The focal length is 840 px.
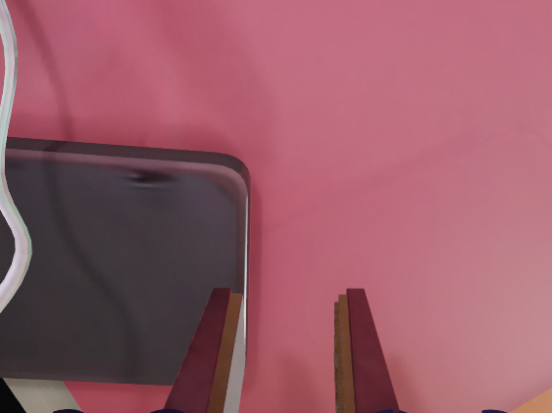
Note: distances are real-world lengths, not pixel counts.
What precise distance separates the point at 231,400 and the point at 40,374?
10.4 cm

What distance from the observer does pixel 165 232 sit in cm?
23.8

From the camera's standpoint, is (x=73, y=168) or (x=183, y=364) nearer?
(x=183, y=364)

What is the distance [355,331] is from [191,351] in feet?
0.12

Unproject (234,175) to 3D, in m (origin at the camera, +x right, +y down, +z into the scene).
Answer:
(-0.011, -0.008, 0.229)

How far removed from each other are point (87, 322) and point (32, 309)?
16mm

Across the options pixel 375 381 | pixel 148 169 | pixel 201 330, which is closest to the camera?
pixel 375 381

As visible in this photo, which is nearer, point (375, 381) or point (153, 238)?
point (375, 381)

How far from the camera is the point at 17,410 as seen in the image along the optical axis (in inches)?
21.57

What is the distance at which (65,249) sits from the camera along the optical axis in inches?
9.52

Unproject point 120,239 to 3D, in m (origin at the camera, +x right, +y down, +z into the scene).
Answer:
(-0.044, 0.009, 0.240)

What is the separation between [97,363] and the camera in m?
0.26

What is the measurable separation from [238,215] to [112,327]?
0.179ft

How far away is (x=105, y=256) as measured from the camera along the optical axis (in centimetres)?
24.2

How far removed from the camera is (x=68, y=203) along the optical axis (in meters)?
0.23

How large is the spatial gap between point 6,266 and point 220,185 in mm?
68

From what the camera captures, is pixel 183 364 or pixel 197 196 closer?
pixel 183 364

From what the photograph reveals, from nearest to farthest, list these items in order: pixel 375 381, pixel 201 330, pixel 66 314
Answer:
pixel 375 381 → pixel 201 330 → pixel 66 314

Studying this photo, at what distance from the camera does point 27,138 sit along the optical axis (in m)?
0.23

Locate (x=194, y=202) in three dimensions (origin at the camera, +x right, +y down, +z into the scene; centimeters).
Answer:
(-2.2, -0.1, 23.3)

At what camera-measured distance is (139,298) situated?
0.816 ft

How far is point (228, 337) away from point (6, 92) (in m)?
0.08

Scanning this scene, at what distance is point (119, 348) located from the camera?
25.8cm
